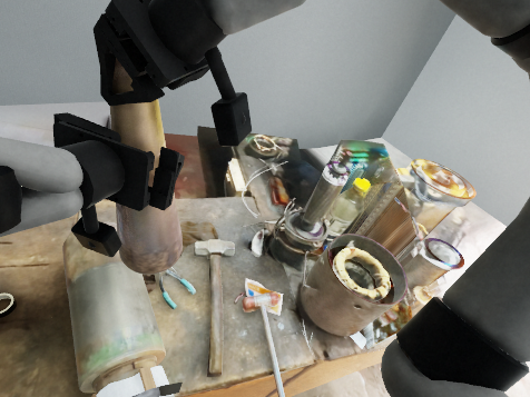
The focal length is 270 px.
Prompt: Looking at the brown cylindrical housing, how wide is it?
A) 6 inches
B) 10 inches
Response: B

